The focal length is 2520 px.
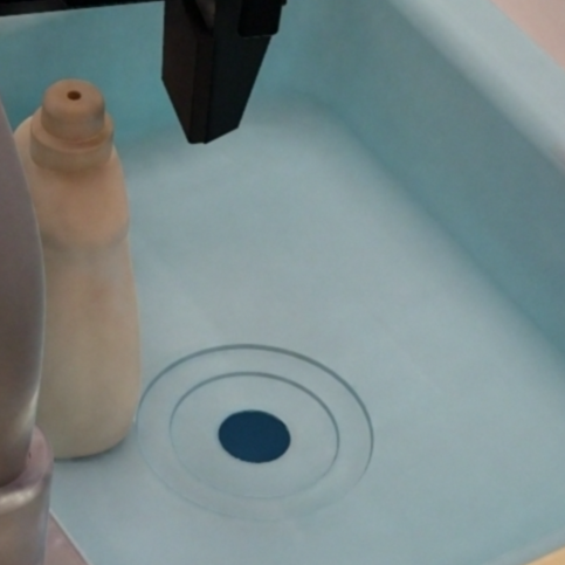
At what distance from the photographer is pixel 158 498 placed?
606 mm

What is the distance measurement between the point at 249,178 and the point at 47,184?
0.432ft

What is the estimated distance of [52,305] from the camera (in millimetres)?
578

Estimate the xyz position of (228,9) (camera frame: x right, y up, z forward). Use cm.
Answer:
(-1.1, 5.8, 53.8)

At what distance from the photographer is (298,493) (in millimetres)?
614

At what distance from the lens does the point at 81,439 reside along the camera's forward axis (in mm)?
604

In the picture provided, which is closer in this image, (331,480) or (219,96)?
(219,96)

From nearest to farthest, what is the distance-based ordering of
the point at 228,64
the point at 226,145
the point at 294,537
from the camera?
the point at 228,64 → the point at 294,537 → the point at 226,145

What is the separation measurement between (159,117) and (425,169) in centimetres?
7.6

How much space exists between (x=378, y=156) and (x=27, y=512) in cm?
25.9

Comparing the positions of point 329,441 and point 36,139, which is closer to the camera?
point 36,139

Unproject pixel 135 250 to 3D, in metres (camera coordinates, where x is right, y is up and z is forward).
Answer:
(-0.039, 0.008, 0.667)

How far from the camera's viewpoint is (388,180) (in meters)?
0.686

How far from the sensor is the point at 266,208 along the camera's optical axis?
684 mm

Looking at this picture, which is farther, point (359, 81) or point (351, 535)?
point (359, 81)

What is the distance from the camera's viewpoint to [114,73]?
670 millimetres

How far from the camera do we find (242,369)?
0.643 metres

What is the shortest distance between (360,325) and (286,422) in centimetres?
3.9

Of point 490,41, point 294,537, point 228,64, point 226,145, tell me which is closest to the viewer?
point 228,64

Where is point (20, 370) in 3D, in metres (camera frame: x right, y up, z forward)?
(-0.044, -0.015, 0.428)

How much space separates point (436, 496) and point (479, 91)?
0.105 metres

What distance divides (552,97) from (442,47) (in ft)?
0.111

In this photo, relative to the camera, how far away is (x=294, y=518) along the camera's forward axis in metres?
0.606
